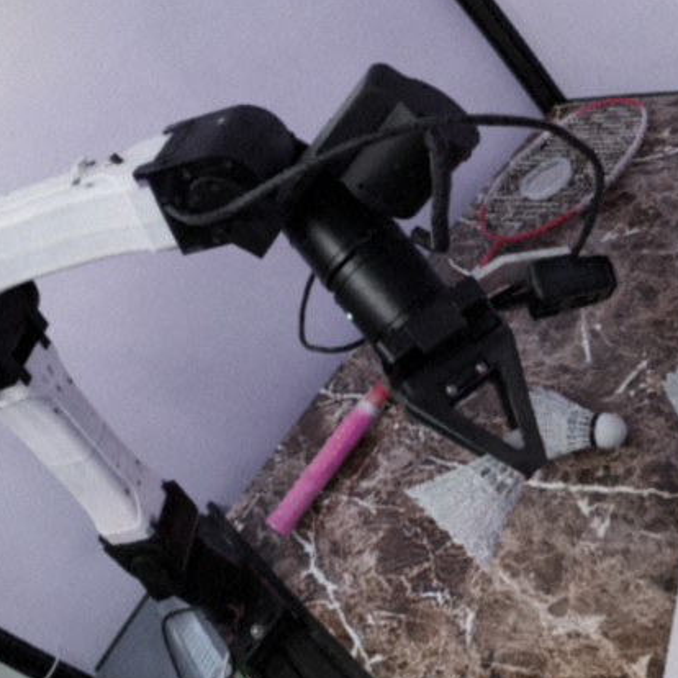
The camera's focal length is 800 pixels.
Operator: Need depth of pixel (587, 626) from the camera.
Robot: 486 millimeters
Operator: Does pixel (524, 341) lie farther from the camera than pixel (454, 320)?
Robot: yes
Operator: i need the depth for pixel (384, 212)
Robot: 434 millimeters
